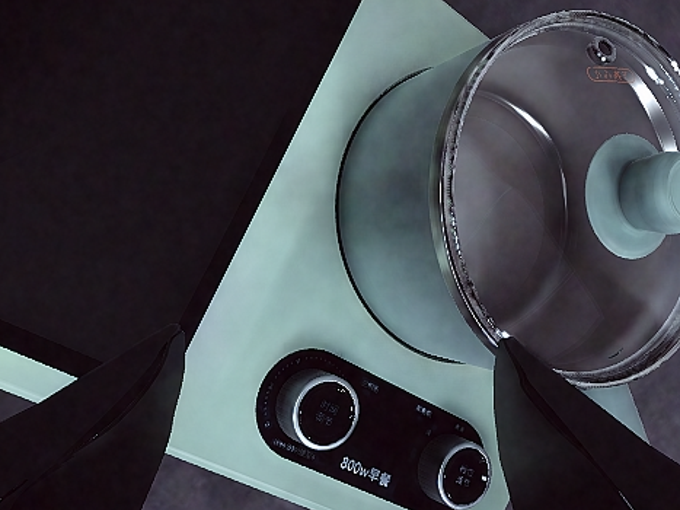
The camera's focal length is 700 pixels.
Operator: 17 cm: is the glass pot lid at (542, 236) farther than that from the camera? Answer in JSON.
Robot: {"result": true}
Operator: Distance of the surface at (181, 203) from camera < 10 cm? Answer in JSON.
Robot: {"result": false}
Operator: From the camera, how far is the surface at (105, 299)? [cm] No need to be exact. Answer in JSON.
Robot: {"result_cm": 30}
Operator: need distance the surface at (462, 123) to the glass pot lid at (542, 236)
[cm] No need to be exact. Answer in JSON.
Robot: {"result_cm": 5}
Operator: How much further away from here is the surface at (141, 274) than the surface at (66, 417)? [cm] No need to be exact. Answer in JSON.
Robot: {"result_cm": 21}
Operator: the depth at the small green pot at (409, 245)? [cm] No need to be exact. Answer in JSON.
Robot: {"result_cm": 28}
